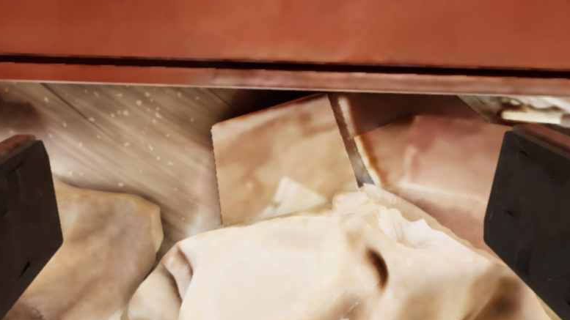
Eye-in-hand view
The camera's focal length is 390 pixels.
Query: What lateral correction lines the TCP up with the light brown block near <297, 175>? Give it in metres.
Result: right by 0.019 metres
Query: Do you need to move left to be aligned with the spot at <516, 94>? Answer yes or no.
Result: no
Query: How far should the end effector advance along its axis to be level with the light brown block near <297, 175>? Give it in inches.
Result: 3.9 inches
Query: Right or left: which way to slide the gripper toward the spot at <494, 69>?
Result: right
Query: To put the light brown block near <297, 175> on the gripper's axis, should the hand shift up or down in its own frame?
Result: down
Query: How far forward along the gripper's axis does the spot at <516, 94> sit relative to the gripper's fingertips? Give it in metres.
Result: 0.090 metres
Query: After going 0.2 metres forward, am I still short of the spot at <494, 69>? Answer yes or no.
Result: no
